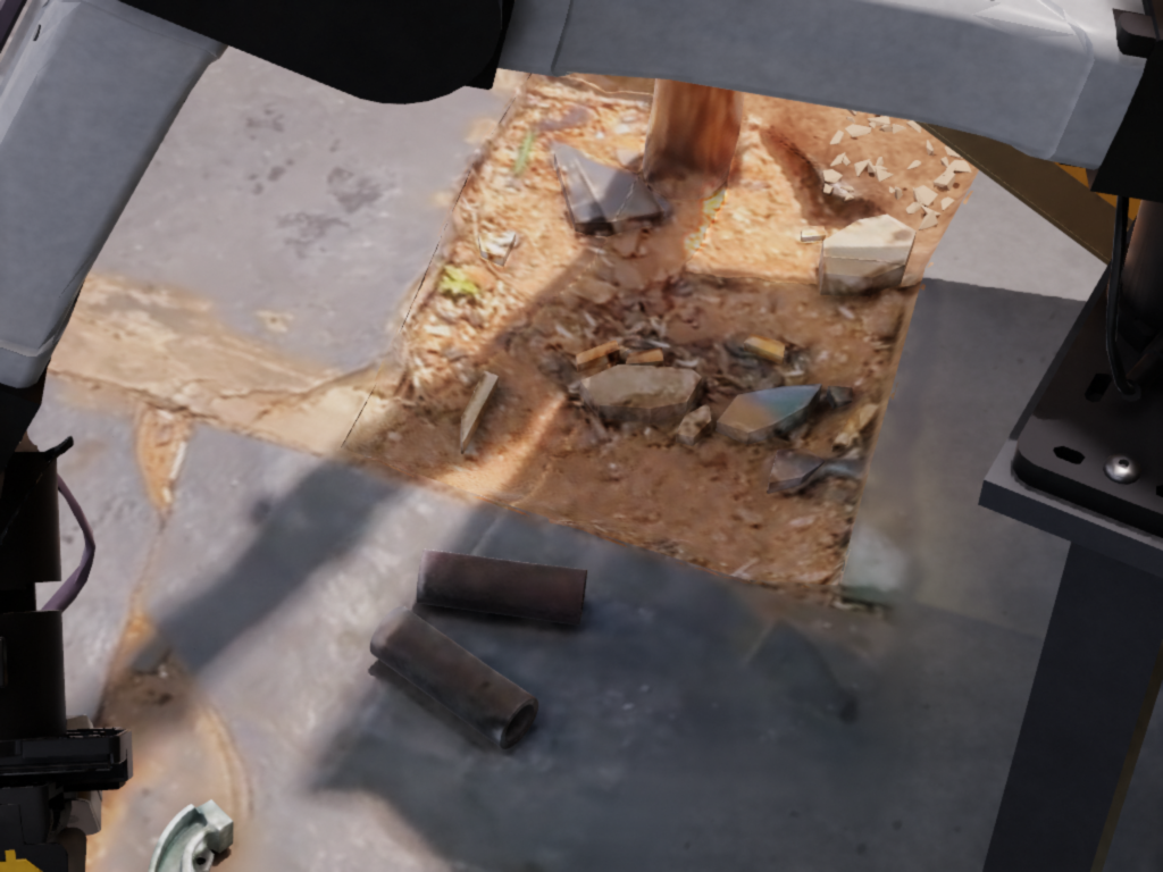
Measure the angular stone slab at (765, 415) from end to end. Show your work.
True size ≈ 5.6 cm
Opposite edges: (716, 424), (816, 406)
Apparent size = √((816 - 716)² + (424 - 406)²) = 102 px
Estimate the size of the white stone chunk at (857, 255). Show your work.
True size ≈ 4.9 cm
Opposite edges: (820, 255), (910, 255)
Apparent size = 910 - 820 = 90 px
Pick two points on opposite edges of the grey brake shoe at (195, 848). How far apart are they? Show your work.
True size ≈ 2.5 cm
Opposite edges: (168, 825), (212, 863)
Apparent size = √((212 - 168)² + (863 - 825)²) = 58 px
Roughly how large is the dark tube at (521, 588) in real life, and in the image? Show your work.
True size ≈ 7.9 cm
Opposite edges: (418, 575), (583, 597)
Apparent size = √((583 - 418)² + (597 - 575)²) = 166 px
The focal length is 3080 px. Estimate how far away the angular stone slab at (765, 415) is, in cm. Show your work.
Distance from the camera = focal length × true size / apparent size = 3080 × 5.6 / 102 = 169.1 cm
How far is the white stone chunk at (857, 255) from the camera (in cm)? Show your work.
Distance from the camera = focal length × true size / apparent size = 3080 × 4.9 / 90 = 167.7 cm
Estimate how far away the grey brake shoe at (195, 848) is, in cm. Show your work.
Distance from the camera = focal length × true size / apparent size = 3080 × 2.5 / 58 = 132.8 cm
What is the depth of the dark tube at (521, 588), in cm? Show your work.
Distance from the camera = focal length × true size / apparent size = 3080 × 7.9 / 166 = 146.6 cm
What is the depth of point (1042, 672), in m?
1.18
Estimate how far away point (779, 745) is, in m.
1.43
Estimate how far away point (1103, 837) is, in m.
1.24
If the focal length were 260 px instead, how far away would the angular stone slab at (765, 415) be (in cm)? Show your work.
Distance from the camera = focal length × true size / apparent size = 260 × 5.6 / 102 = 14.3 cm
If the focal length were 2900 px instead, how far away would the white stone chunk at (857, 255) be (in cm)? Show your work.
Distance from the camera = focal length × true size / apparent size = 2900 × 4.9 / 90 = 157.9 cm
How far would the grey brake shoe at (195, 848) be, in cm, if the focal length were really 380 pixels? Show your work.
Distance from the camera = focal length × true size / apparent size = 380 × 2.5 / 58 = 16.4 cm
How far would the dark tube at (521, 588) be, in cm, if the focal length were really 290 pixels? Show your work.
Distance from the camera = focal length × true size / apparent size = 290 × 7.9 / 166 = 13.8 cm
